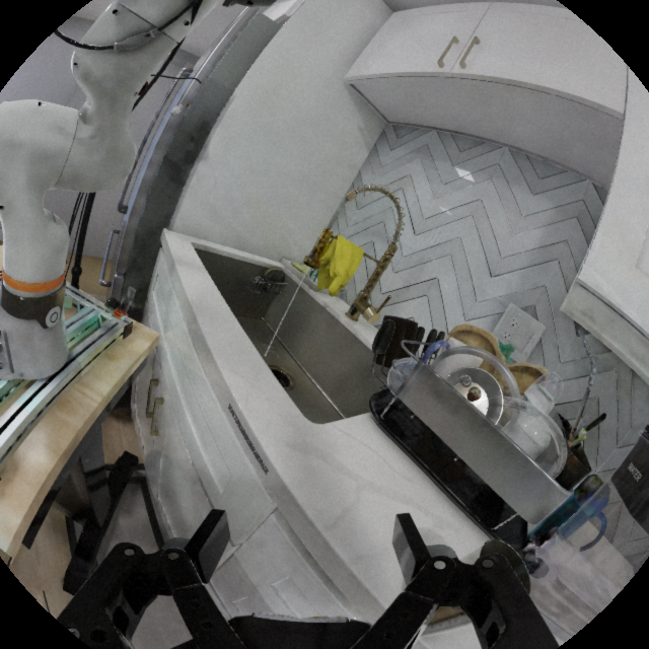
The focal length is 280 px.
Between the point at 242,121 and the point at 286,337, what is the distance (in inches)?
30.59

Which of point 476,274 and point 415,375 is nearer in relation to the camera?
point 415,375

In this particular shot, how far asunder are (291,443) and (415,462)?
0.635 feet

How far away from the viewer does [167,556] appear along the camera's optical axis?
65 mm

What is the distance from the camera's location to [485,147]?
0.681m

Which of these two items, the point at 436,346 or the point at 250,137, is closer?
the point at 436,346

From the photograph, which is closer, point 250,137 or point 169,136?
point 169,136

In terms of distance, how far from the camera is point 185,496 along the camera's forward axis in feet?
1.572

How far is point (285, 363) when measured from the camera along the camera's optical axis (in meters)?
0.920

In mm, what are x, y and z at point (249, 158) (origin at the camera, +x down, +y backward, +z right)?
(-552, -778, -248)

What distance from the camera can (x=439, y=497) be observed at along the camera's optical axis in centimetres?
30.6

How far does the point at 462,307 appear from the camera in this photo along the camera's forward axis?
732 millimetres

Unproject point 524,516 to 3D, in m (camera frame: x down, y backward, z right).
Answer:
(0.240, -0.218, 0.250)

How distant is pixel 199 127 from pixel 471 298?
38.81 inches

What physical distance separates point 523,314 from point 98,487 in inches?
47.04

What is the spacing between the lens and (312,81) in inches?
27.60

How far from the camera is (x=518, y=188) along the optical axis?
0.613 m

